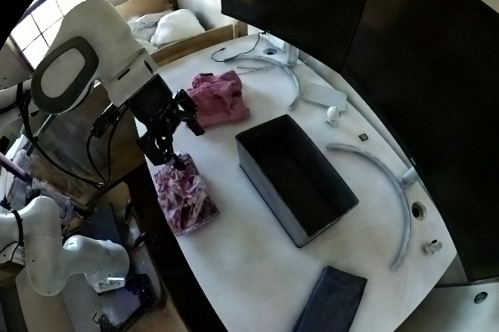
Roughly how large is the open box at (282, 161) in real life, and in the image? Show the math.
Real size ≈ 31.9 cm
Edge pixels: (257, 125), (330, 227)
Size in the image = sqrt((330 - 257)^2 + (227 - 125)^2) = 125 px
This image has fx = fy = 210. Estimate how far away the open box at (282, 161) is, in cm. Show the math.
Distance from the camera = focal length * real size / size in the image = 210 * 31.9 / 125 = 53.6 cm
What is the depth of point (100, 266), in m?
0.470
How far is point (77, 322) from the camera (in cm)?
50.5
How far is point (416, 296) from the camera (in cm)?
46.9
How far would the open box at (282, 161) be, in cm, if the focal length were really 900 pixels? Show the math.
Distance from the camera = focal length * real size / size in the image = 900 * 31.9 / 125 = 229.7 cm
